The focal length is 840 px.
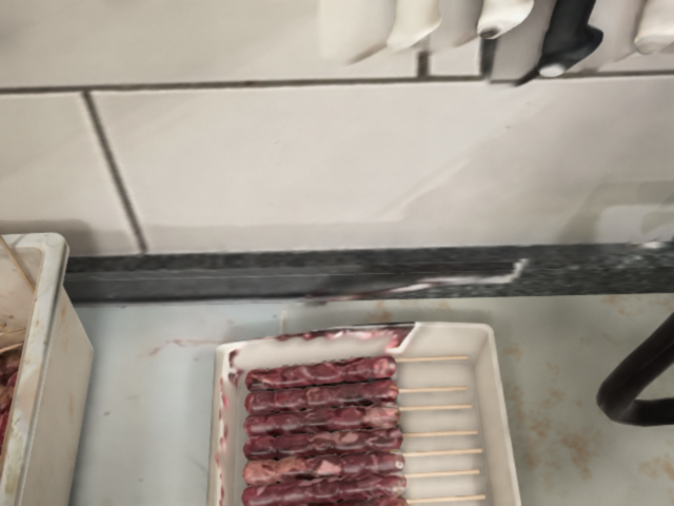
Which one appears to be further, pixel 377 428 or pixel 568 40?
pixel 377 428

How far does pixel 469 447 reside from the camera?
0.79 meters

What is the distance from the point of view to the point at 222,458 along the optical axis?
760 millimetres

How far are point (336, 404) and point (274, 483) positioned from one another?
9.6 centimetres

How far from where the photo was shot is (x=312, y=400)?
804mm

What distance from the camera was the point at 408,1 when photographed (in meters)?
0.58

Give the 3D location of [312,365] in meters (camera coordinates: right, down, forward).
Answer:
(-0.024, 0.111, 0.828)

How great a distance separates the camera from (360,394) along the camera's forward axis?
0.81 metres

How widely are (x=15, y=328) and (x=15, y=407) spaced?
19.2 cm

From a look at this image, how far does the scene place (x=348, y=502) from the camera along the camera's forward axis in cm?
74.8

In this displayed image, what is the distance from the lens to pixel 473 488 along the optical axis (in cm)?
76.8

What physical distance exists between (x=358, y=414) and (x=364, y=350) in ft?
0.23

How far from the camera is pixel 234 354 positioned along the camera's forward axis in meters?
0.81

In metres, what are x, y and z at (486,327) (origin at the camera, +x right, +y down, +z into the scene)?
(0.144, 0.072, 0.810)

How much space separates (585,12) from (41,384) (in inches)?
19.54

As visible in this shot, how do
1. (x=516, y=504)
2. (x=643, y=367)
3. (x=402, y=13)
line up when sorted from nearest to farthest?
(x=643, y=367) → (x=402, y=13) → (x=516, y=504)

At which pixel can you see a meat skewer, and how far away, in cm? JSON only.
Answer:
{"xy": [319, 401], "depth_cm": 80.4}

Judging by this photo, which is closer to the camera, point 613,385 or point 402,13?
point 613,385
